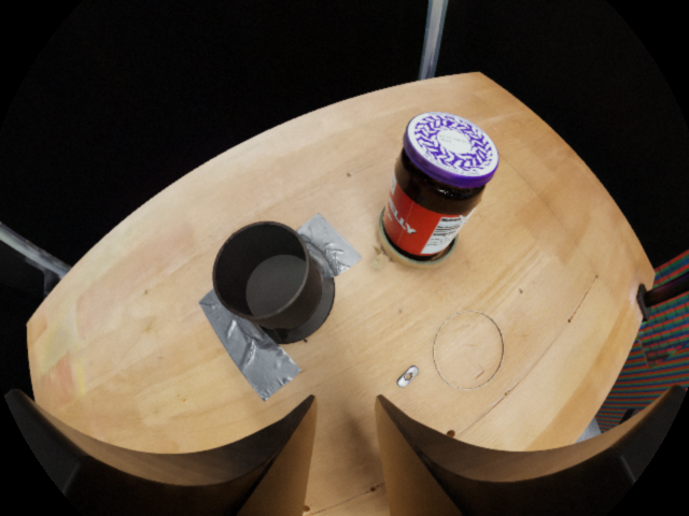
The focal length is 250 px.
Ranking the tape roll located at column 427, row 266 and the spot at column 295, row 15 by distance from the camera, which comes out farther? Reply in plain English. The spot at column 295, row 15 is farther.
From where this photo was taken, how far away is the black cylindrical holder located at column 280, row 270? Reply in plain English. I'd estimate 24.7 cm.
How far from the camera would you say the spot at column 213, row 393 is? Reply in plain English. It's about 20.3 cm away.
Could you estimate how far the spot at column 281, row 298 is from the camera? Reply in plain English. 23.6 cm.
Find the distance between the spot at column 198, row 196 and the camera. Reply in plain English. I'd say 29.3 cm.
